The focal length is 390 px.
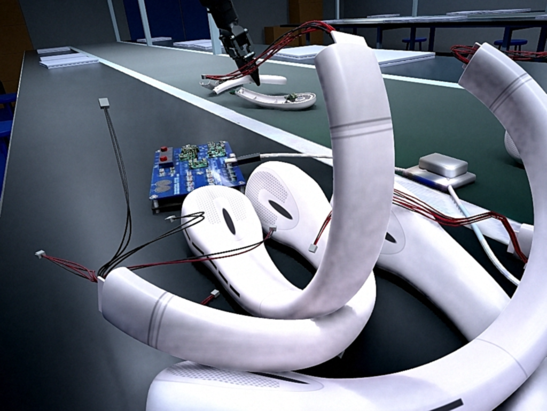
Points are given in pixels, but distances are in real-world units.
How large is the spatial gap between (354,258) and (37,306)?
0.252 m

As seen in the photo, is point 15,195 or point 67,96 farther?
point 67,96

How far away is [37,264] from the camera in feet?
1.121

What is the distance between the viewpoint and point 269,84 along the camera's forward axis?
1084mm

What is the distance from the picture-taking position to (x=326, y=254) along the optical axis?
15.5 centimetres

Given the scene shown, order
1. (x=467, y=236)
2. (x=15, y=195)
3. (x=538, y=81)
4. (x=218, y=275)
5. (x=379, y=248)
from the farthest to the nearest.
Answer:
(x=538, y=81) → (x=15, y=195) → (x=467, y=236) → (x=218, y=275) → (x=379, y=248)

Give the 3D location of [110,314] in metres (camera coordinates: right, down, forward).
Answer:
(-0.070, 0.047, 0.170)

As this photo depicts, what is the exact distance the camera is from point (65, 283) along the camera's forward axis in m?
0.312

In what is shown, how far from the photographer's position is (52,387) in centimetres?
22.4

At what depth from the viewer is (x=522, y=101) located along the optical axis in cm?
19.9

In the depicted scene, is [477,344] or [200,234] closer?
[477,344]

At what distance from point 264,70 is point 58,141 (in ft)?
2.643

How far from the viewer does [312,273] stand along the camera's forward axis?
0.987 feet

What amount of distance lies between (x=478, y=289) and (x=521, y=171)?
0.285m

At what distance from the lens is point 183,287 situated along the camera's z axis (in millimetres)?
297

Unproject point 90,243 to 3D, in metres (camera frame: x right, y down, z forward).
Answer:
(-0.170, 0.035, 0.367)

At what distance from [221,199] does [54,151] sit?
1.502 feet
